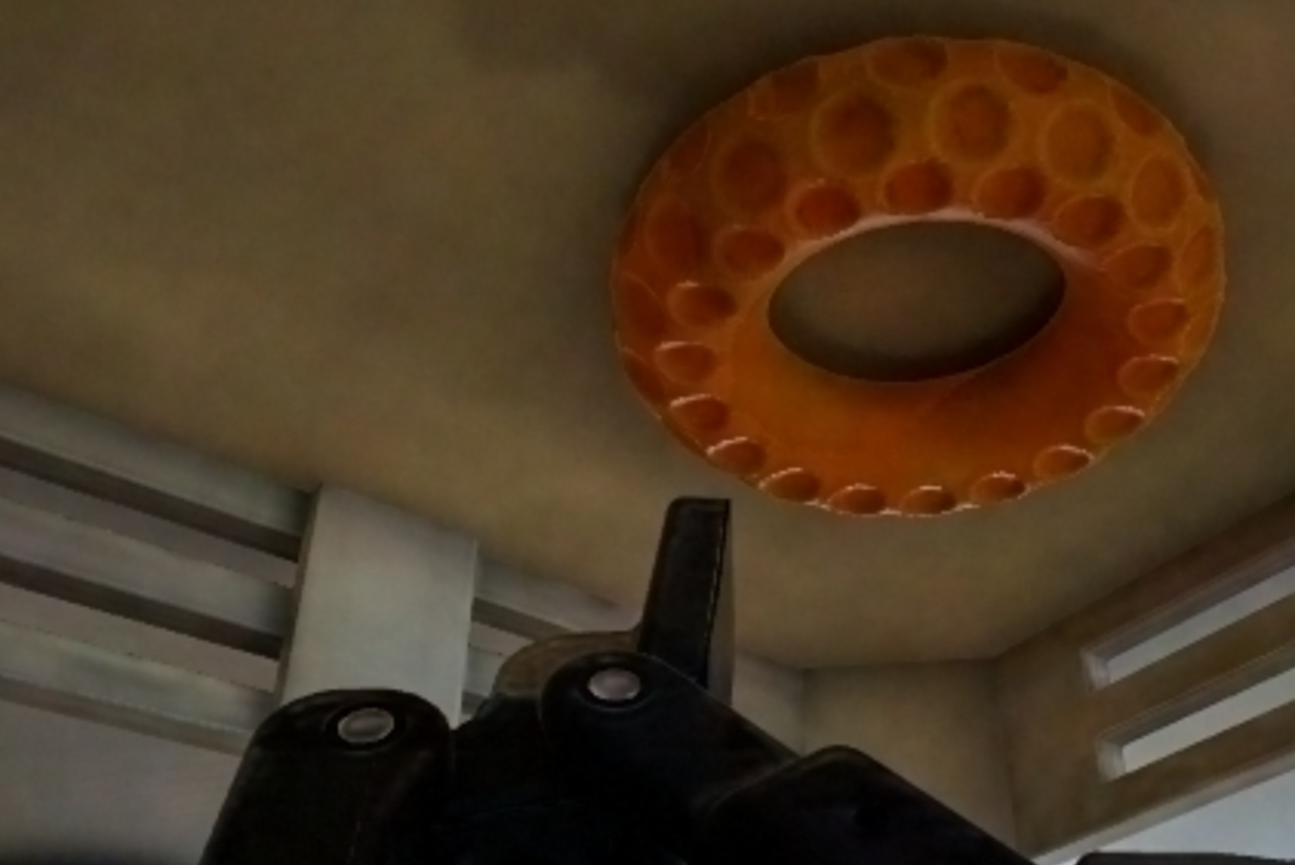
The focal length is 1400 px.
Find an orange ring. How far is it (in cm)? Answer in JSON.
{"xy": [878, 130], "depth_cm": 16.9}
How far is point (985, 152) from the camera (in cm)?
16.9
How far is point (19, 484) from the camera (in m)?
0.256
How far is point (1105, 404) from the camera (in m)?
0.209
